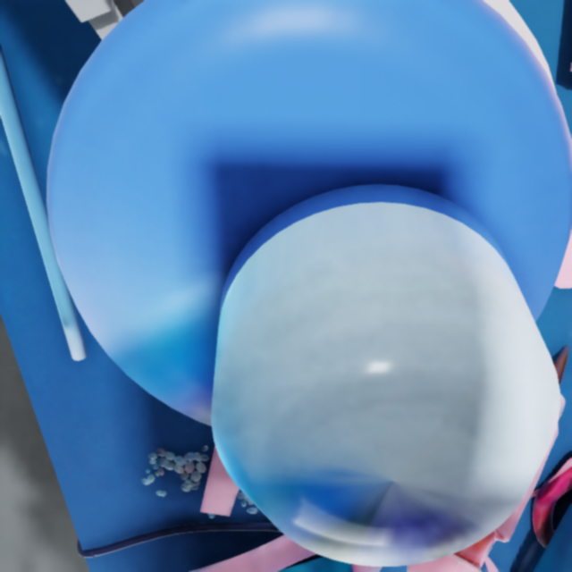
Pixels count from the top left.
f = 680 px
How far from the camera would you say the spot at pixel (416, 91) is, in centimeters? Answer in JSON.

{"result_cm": 6.6}

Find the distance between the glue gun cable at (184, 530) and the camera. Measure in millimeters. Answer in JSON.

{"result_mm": 382}

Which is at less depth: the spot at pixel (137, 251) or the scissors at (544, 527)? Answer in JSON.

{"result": "spot at pixel (137, 251)"}

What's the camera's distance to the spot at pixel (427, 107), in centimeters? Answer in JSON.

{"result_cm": 6.7}

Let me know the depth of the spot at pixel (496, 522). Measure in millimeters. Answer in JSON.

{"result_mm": 61}

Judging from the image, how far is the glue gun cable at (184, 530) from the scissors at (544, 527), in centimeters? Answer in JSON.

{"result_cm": 19.7}

